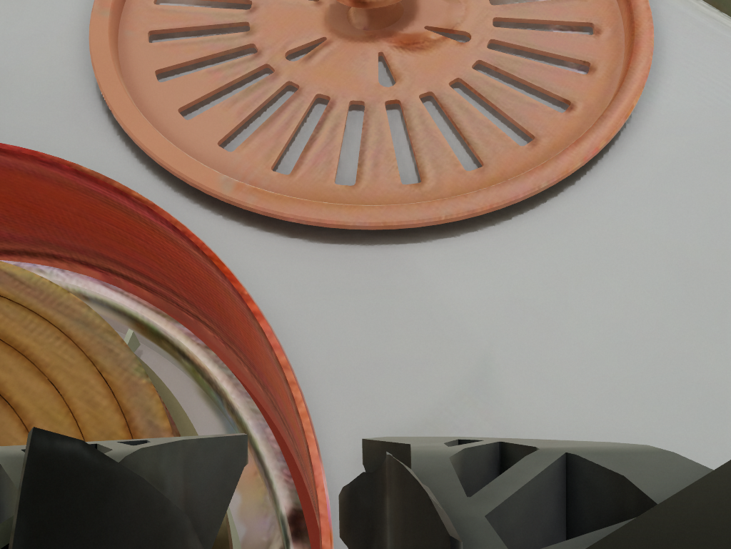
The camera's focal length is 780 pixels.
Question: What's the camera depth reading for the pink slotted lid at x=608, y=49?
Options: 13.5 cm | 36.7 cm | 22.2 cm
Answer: 22.2 cm

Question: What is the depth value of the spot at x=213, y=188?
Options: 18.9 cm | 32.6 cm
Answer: 18.9 cm

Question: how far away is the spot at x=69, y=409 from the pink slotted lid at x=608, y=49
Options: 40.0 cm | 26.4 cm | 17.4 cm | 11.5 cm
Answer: 17.4 cm

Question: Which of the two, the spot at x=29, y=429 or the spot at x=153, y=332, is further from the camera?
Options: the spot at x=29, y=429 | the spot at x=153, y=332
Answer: the spot at x=153, y=332

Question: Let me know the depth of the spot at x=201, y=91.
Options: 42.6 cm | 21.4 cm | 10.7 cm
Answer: 21.4 cm

